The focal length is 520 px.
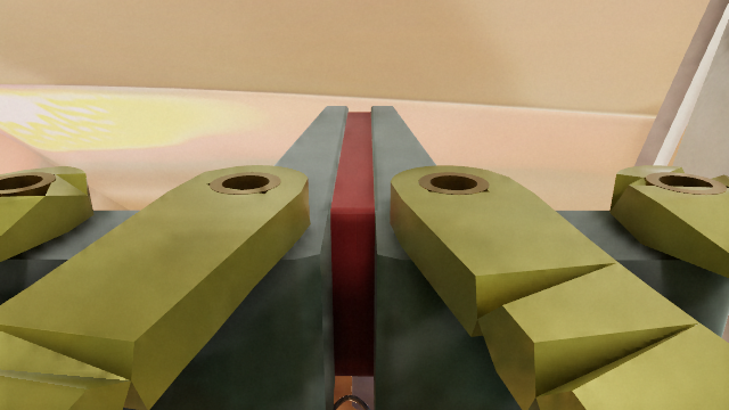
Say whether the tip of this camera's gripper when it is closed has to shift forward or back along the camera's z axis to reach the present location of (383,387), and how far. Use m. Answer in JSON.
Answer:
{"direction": "back", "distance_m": 0.062}

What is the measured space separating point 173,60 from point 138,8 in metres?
0.040

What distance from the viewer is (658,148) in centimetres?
7.2

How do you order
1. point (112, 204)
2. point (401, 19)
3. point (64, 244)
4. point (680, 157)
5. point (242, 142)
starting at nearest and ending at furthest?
point (64, 244)
point (401, 19)
point (680, 157)
point (242, 142)
point (112, 204)

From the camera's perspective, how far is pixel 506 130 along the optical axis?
0.178 metres

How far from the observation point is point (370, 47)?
0.443 ft

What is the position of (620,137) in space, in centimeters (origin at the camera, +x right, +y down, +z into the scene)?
(8.0, -2.1, 16.3)

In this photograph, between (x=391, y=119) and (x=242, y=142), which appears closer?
(x=391, y=119)

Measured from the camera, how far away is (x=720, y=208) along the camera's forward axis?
0.040 metres

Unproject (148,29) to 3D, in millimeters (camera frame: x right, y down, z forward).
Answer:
(-62, -51, 151)

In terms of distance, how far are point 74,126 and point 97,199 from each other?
0.390 ft

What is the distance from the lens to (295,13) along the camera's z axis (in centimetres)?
12.3

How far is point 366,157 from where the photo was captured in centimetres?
7.3

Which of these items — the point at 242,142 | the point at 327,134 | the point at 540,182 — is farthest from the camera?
the point at 242,142

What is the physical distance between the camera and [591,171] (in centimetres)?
18.9

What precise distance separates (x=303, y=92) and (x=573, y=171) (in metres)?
0.103

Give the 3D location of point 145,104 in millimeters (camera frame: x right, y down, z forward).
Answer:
(-99, -46, 236)

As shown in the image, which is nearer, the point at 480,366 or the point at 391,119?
the point at 480,366

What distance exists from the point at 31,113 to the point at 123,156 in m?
0.052

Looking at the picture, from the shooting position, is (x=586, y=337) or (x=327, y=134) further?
(x=327, y=134)

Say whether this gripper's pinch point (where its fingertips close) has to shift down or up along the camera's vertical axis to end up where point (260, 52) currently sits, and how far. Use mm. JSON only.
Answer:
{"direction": "up", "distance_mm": 36}

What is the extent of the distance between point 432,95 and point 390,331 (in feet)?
0.427

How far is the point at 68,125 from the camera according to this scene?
11.29 inches

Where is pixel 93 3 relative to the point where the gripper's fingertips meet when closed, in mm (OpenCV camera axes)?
(-72, -46, 32)

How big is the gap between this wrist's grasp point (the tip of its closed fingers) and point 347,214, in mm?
55

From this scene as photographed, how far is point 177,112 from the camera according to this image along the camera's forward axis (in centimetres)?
23.6

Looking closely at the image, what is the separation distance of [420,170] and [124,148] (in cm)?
29.3
